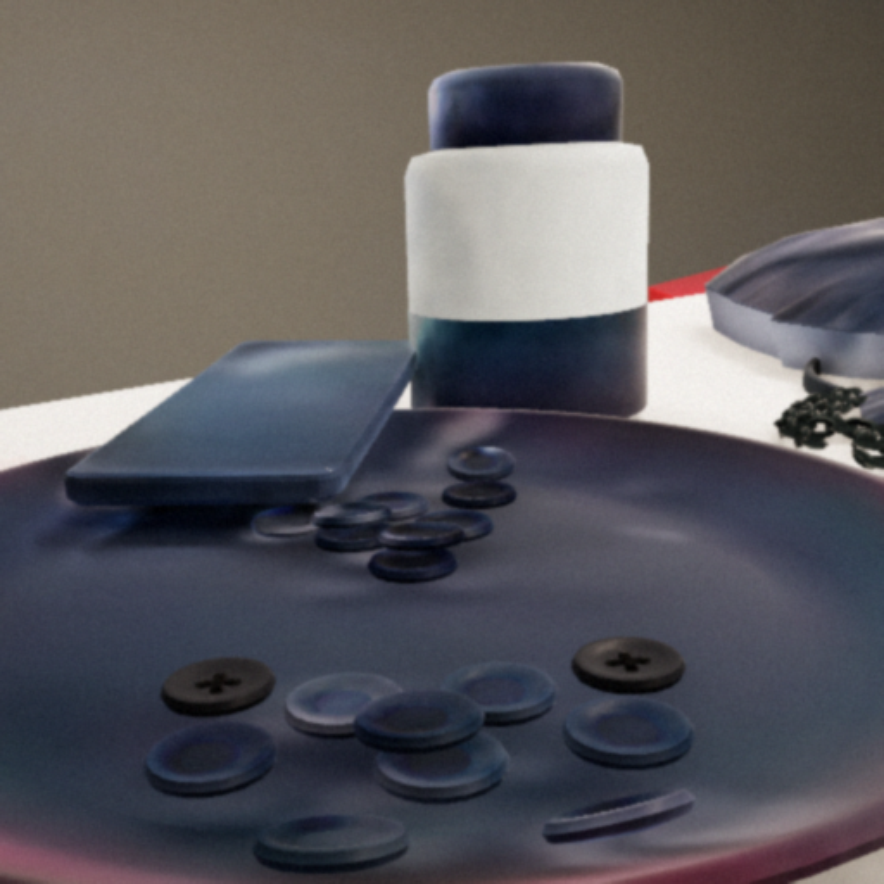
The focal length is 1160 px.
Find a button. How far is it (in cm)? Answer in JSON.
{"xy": [637, 726], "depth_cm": 17.5}
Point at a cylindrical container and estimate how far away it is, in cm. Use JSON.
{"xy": [530, 116], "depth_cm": 36.3}
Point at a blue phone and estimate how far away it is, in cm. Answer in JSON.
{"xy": [239, 437], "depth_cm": 30.5}
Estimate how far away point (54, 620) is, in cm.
23.5
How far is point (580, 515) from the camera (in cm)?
28.7
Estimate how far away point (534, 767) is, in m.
0.169
